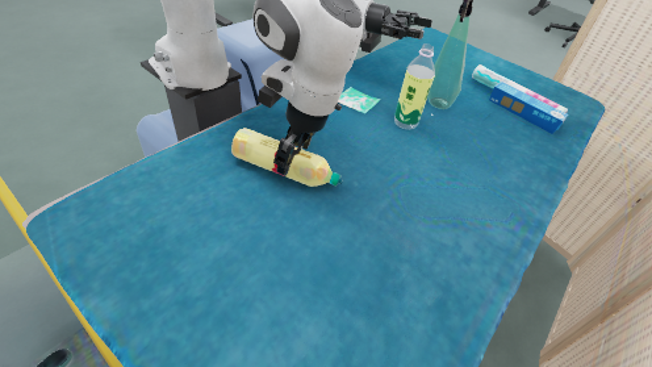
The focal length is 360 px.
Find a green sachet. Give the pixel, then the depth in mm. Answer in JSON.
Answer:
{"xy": [355, 97], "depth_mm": 1001}

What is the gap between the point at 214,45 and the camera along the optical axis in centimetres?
91.5

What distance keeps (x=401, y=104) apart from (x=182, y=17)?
0.540m

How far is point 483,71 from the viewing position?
1115 mm

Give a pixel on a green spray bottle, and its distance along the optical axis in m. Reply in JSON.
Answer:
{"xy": [450, 58], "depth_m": 0.908}

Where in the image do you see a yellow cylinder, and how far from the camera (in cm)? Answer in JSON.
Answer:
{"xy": [253, 150], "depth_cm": 74.4}

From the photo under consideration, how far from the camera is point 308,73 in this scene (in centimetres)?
55.7

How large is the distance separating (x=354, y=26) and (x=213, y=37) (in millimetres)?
523

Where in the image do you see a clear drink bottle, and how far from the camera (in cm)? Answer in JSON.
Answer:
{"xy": [412, 96], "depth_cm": 85.5}

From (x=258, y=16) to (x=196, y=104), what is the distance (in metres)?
0.458

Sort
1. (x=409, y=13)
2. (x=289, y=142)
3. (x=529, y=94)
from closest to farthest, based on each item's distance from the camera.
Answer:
(x=289, y=142), (x=409, y=13), (x=529, y=94)

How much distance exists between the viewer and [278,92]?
0.617 metres

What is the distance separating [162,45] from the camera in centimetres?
93.4

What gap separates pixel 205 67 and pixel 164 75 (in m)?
0.123

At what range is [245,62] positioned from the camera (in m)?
1.084

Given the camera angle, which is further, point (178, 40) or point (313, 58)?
point (178, 40)

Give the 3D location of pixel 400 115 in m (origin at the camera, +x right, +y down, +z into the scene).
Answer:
(0.188, -0.174, 0.906)

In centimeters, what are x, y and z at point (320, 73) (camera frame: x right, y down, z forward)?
(-0.9, -16.7, 54.6)

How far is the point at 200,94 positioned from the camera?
3.129 ft

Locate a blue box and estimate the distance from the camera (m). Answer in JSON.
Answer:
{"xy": [513, 99], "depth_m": 1.016}

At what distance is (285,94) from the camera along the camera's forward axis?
0.607m

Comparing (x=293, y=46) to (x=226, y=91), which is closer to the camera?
(x=293, y=46)
